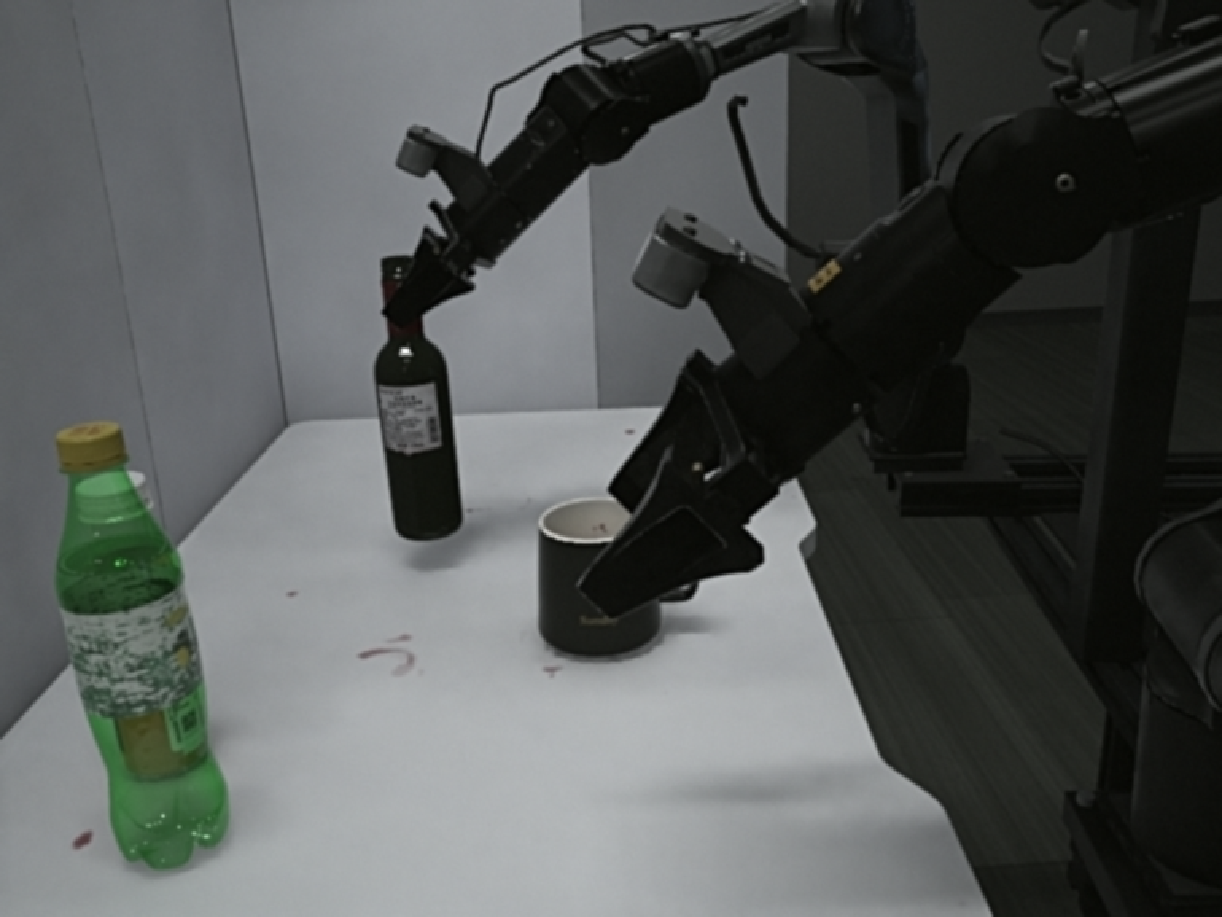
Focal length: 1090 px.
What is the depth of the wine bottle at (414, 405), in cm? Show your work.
True size ≈ 18.2 cm
Edges: (405, 328), (431, 541)
Size in the image = √((431 - 405)² + (541 - 328)²) = 215 px
Distance = focal length · true size / size in the image = 1090 · 18.2 / 215 = 92.3 cm
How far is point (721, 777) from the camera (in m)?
0.66
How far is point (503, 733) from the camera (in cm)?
70.9
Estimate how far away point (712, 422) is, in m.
0.53
